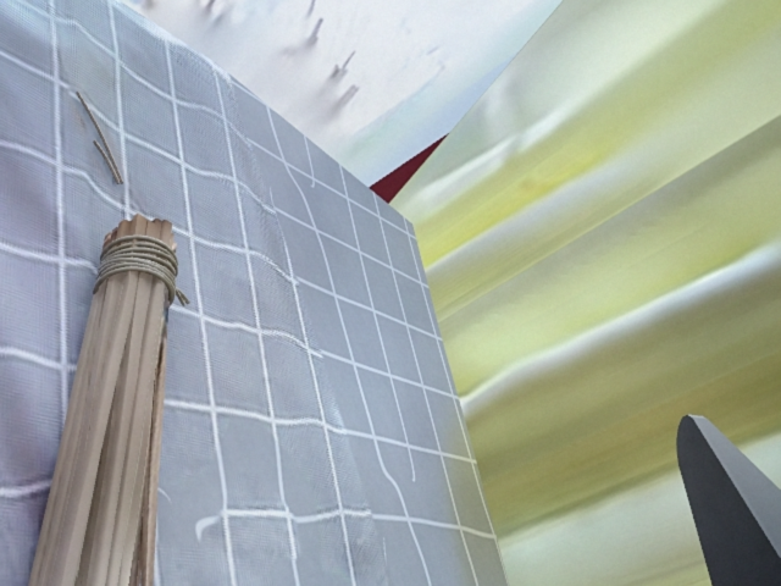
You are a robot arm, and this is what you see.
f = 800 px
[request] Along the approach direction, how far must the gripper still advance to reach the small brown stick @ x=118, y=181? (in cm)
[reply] ~26.9 centimeters.
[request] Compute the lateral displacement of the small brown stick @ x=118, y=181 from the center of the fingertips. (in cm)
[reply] 12.4 centimeters left.
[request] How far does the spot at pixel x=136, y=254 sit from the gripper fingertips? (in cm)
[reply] ~25.4 centimeters.
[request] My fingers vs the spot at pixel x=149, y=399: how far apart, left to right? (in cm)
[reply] 8.5 centimeters left.
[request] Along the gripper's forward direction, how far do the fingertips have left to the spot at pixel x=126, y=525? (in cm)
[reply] ~10.1 centimeters.
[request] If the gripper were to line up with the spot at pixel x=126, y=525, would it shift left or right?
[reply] Left.
